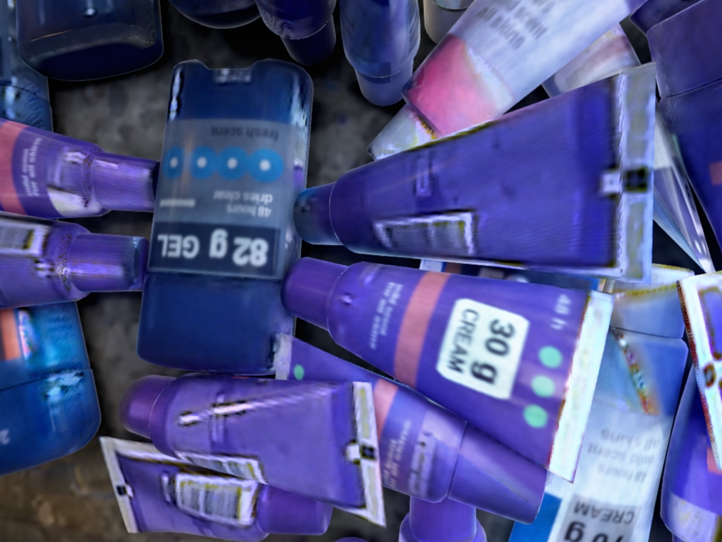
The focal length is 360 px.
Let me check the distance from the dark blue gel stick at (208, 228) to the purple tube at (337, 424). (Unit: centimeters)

8.3 cm

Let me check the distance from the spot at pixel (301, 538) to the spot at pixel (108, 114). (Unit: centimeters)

21.0 cm

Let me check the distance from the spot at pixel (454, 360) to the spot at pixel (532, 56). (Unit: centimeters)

9.6 cm

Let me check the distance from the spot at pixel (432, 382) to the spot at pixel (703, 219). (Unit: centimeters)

12.8 cm

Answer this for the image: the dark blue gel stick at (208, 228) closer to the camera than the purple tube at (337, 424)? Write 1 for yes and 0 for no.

0

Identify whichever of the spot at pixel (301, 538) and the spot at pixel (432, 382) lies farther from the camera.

The spot at pixel (301, 538)

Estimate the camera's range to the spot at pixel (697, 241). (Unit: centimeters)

11.2 cm

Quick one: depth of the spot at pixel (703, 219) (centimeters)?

13.8 cm

